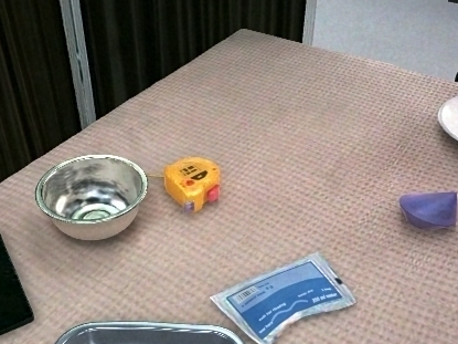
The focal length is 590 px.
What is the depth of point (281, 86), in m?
1.00
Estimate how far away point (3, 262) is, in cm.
68.1
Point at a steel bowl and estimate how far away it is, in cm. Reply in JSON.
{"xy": [78, 199], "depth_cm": 77.0}
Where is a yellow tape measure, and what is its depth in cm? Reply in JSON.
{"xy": [201, 175], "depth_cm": 76.3}
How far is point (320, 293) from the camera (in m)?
0.63
